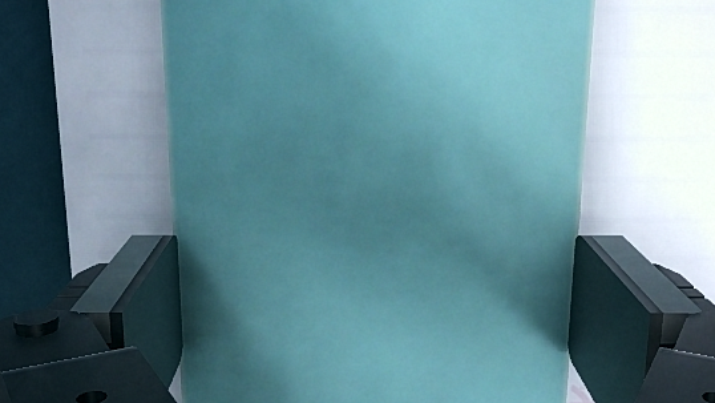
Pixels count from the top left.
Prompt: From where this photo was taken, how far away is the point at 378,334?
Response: 146 millimetres

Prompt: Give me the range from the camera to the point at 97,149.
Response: 165 millimetres

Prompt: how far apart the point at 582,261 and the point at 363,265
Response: 35 millimetres

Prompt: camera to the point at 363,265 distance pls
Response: 143 millimetres

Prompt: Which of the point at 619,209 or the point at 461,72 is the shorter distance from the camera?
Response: the point at 461,72

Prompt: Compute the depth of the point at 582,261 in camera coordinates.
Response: 138 millimetres

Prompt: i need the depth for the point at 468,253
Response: 143 millimetres

